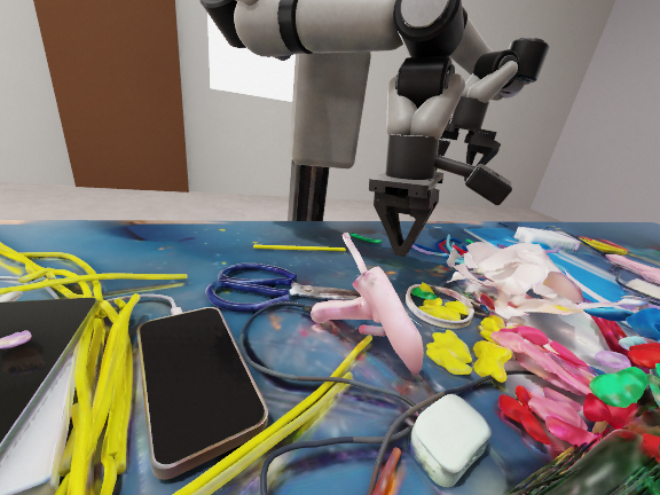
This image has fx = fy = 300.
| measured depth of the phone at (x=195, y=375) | 25.3 centimetres |
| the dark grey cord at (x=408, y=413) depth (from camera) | 23.9 centimetres |
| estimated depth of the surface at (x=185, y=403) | 23.0 centimetres |
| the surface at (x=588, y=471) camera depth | 19.3 centimetres |
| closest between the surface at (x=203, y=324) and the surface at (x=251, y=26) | the surface at (x=203, y=324) |
